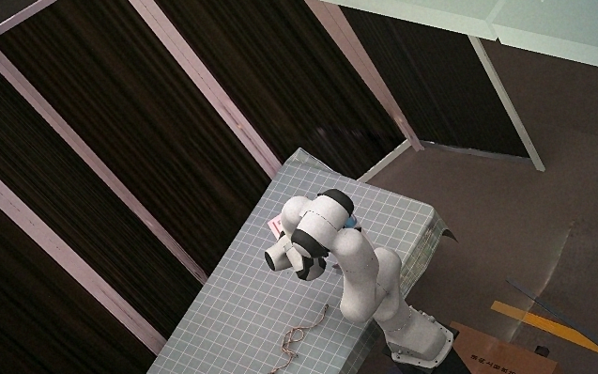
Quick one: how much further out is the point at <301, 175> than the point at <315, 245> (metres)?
Around 1.14 meters deeper.
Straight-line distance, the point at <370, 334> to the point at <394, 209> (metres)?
Somewhere around 0.47 meters.
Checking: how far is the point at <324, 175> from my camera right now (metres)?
It's 4.89 meters away.
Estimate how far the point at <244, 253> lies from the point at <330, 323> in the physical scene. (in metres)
Around 0.51 meters.
